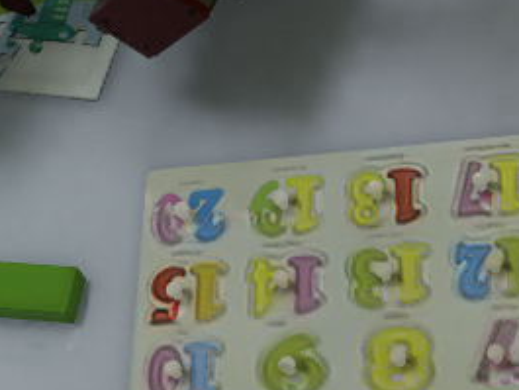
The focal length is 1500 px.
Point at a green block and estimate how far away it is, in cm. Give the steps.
Location: (30, 292)
Endpoints: (26, 319), (30, 264)
Span in pixels = sqrt((30 - 26)^2 + (319 - 264)^2) = 55 px
Physical span: about 3.2 cm
Depth = focal length * physical span / span in pixels = 1500 * 3.2 / 55 = 87.3 cm
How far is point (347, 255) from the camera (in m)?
0.827
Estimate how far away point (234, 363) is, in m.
0.813
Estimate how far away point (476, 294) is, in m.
0.799
